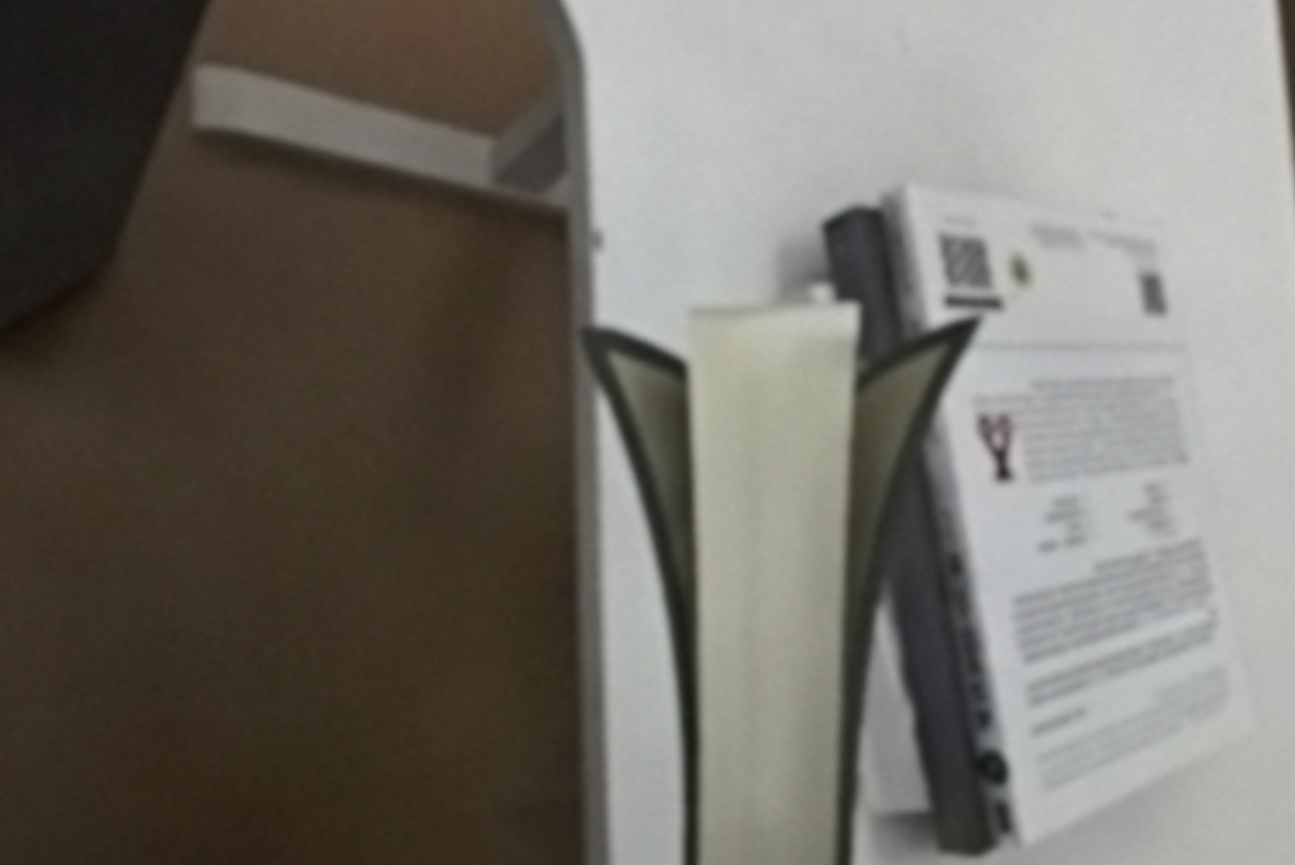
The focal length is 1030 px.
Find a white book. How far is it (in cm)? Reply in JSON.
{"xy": [1010, 442], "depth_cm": 41.1}
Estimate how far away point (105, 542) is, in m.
0.86
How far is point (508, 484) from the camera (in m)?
1.08
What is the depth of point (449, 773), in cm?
101.3
